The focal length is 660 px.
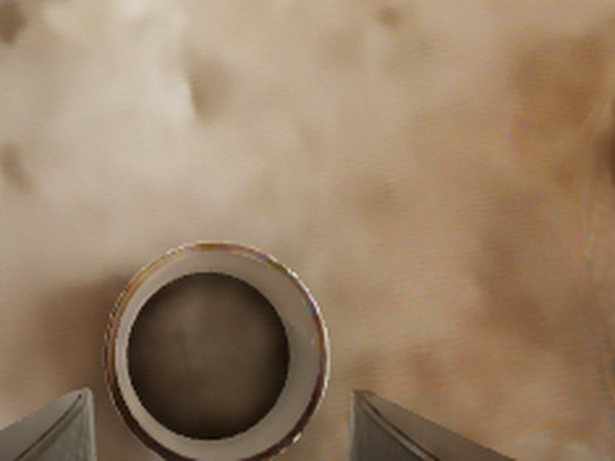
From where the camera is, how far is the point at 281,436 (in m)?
0.177

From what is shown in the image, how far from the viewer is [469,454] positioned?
72mm

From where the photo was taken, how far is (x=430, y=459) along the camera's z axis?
69mm

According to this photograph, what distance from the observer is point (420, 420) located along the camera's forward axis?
0.087 m

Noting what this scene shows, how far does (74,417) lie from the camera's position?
0.260 feet

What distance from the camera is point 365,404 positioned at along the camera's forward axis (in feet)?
0.308

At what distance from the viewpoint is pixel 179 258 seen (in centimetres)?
17.7

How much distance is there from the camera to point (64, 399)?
9.0 centimetres

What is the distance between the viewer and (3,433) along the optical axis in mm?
71
